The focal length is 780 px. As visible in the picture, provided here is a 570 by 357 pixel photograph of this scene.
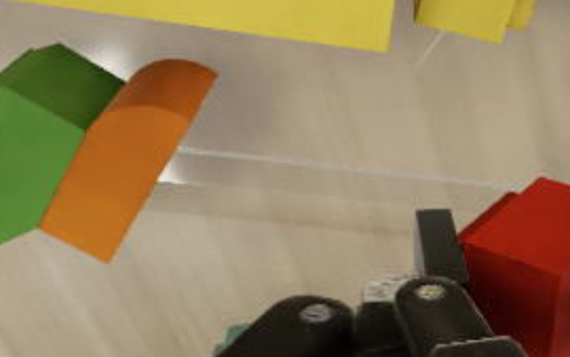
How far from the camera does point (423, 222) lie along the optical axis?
0.155 metres

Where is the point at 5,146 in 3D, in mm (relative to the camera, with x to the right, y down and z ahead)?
(-65, -7, 191)

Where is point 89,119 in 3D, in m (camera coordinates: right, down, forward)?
(-0.045, -0.014, 0.191)

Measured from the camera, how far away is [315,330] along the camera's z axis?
0.371 ft

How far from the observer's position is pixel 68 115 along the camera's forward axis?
0.188 m

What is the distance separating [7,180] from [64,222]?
0.016 metres

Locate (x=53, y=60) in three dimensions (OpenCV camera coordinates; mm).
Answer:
(-57, -29, 203)

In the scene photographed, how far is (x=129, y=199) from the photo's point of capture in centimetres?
19.4

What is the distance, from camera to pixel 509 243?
137 millimetres

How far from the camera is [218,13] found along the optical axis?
0.157 meters

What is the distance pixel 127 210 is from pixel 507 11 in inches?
3.96

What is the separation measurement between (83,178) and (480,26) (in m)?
0.099

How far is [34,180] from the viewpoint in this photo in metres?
0.194

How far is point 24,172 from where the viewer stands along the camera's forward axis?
0.634 ft

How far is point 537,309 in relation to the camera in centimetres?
13.4
